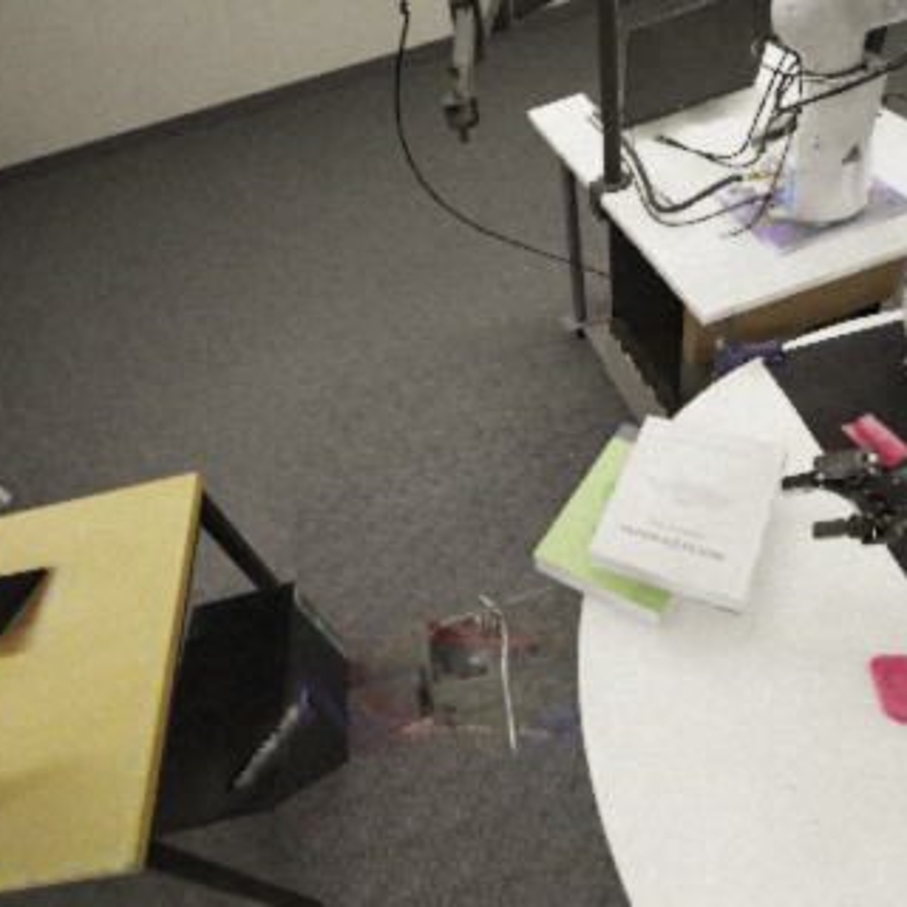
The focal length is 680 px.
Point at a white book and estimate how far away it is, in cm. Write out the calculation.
Location: (695, 531)
Endpoints: (618, 482), (764, 531)
Size in pixels = √((764 - 618)² + (531 - 482)²) = 154 px
Actual size ≈ 18.2 cm
Depth = focal length · actual size / size in pixels = 680 · 18.2 / 154 = 80.4 cm
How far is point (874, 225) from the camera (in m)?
1.182
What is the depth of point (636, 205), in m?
1.367
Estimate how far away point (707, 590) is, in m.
0.783
